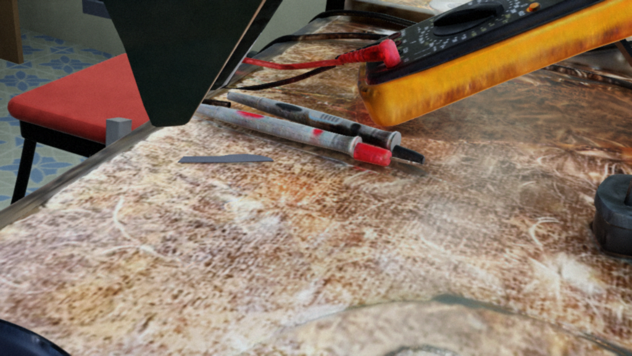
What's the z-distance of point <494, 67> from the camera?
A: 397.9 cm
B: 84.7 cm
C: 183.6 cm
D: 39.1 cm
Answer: D
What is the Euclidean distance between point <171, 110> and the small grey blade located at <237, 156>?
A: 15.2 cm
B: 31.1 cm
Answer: A
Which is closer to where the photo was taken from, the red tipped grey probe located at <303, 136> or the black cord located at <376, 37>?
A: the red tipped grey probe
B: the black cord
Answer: A
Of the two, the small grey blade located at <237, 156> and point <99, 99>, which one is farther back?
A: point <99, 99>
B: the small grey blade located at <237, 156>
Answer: A
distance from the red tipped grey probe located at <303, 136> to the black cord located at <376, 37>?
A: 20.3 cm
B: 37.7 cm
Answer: A
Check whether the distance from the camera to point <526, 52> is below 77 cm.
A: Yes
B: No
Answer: A
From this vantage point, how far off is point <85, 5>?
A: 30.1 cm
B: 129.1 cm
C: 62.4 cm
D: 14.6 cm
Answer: C
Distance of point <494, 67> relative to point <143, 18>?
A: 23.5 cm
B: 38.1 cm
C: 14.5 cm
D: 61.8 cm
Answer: A
